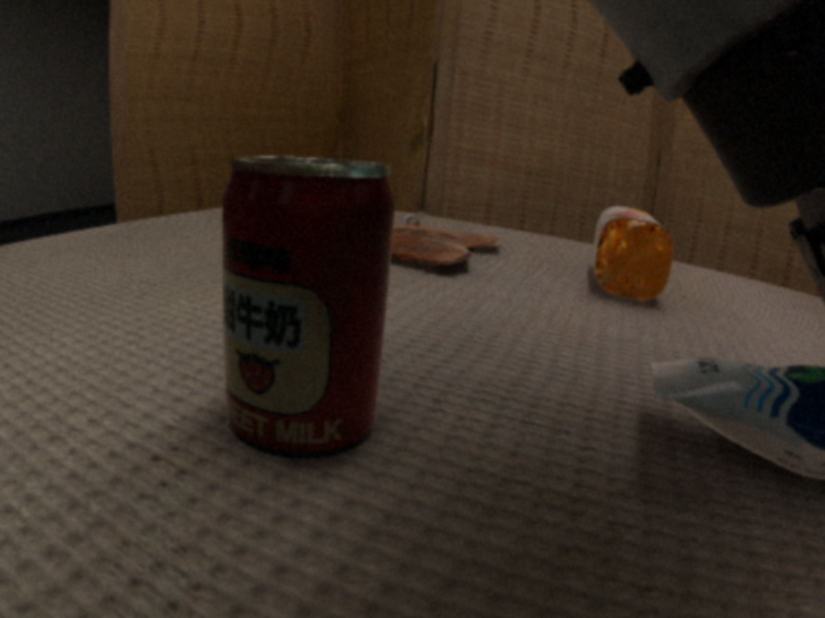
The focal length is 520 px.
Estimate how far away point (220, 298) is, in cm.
30.4
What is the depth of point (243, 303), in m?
0.14
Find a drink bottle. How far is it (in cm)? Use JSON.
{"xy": [630, 268], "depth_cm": 35.6}
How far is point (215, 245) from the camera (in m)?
0.45
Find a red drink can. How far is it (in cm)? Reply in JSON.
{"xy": [328, 369], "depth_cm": 14.6}
